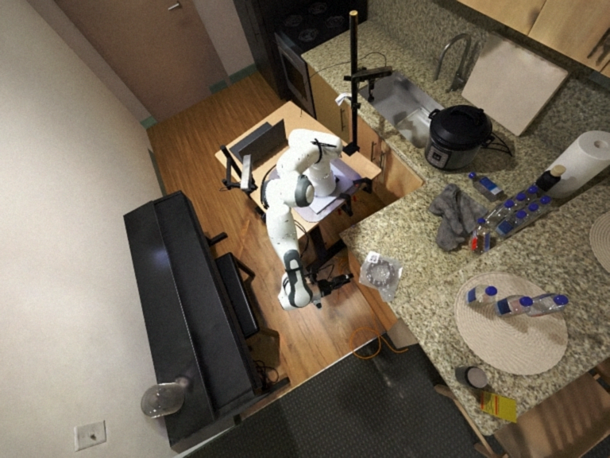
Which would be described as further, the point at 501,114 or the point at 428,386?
the point at 428,386

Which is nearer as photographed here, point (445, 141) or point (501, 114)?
point (445, 141)

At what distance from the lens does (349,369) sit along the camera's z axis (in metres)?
1.891

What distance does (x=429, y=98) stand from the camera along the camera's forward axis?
1.747 metres

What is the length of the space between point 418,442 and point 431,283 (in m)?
1.153

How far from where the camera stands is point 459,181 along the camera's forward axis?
1421 mm

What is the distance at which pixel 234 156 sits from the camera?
70.67 inches

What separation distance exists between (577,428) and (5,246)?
2.298m

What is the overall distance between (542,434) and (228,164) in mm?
1777

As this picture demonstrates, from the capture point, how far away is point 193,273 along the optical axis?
157.7cm

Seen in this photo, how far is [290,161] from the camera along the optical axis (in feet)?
3.263

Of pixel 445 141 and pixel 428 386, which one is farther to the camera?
pixel 428 386

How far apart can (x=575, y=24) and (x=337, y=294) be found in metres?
1.822

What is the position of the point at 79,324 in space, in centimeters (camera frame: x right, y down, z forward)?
(-92.2, 39.0, 109.8)

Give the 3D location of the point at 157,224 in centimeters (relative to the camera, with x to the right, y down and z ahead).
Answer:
(-95.1, -2.8, 173.7)

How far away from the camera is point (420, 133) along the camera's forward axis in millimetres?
1808

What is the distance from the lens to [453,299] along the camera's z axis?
107.9cm
